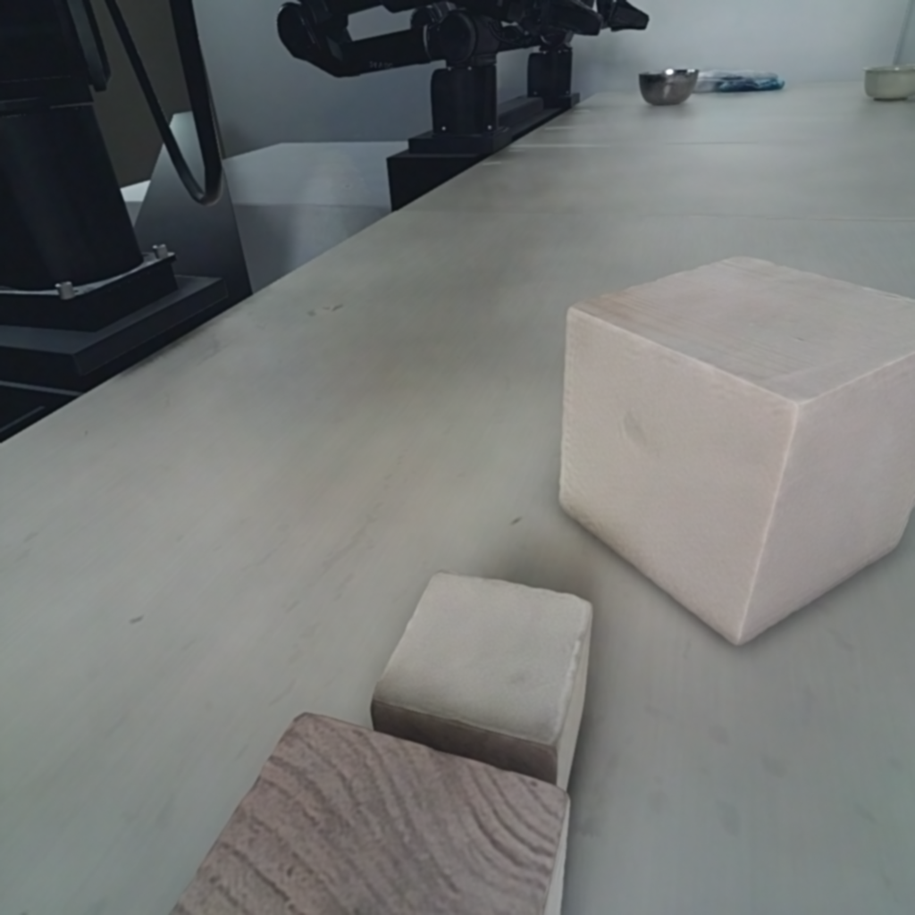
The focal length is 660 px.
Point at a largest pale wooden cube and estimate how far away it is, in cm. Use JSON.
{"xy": [676, 433], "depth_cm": 17.9}
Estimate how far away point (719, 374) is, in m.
0.160
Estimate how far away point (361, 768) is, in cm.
10.8
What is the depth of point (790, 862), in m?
0.139
